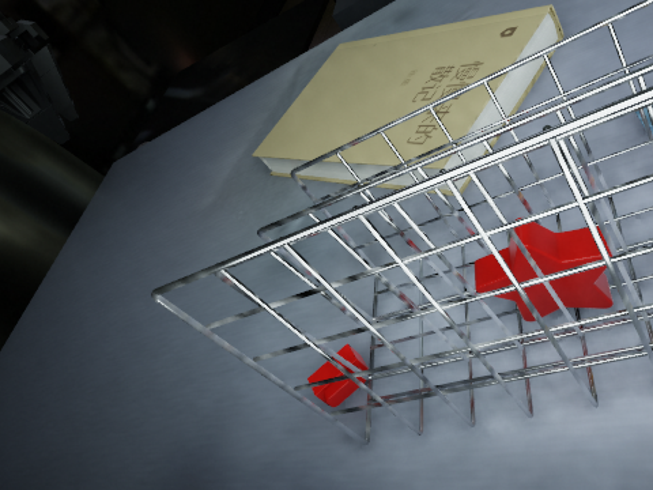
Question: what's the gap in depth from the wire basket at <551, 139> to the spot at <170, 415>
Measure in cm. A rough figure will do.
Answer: 27

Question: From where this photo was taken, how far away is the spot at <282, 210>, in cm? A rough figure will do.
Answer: 50

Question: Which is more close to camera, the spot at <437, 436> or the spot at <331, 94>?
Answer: spot at <437, 436>

